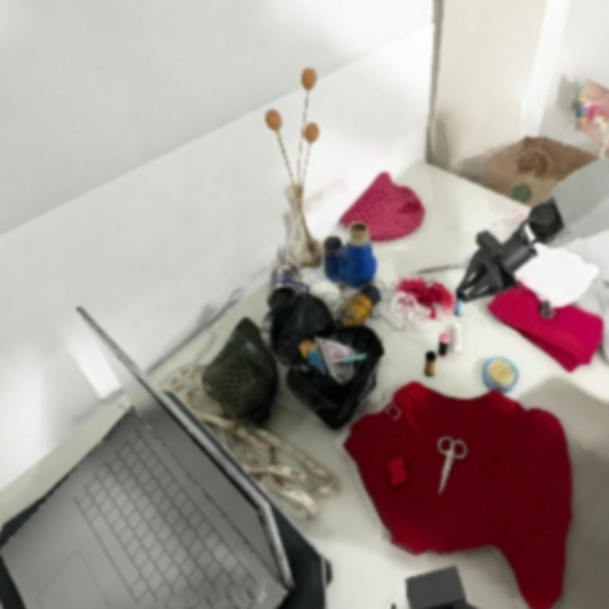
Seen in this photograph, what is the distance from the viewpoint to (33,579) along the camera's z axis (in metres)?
0.742

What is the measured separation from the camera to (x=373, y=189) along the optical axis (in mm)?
1135

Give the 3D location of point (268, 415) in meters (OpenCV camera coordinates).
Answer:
(-0.047, 0.169, 0.855)

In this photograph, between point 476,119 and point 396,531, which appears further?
point 476,119

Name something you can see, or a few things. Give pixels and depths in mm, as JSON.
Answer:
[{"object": "folded red cloth", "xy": [573, 346], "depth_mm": 809}, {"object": "black pouch", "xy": [287, 329], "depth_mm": 846}, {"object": "red garment", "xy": [533, 497], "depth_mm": 695}, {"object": "clear plastic packet", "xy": [317, 350], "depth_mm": 770}, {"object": "raspberry crochet hat", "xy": [398, 205], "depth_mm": 1123}]

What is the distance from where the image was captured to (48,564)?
2.437ft

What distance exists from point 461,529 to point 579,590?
0.535 ft

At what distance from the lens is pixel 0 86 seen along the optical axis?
524mm

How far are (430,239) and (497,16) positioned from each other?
571 mm

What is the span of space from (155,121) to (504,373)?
70.5cm

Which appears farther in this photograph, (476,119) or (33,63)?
(476,119)

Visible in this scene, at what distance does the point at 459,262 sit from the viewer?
3.261 feet

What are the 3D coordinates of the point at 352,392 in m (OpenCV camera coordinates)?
(0.089, 0.125, 0.774)

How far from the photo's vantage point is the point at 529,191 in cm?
112.5

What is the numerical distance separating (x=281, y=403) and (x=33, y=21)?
0.665 m

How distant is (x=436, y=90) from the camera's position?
1.113 metres

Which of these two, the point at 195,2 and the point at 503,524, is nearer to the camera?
the point at 195,2

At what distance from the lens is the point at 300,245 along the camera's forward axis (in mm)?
975
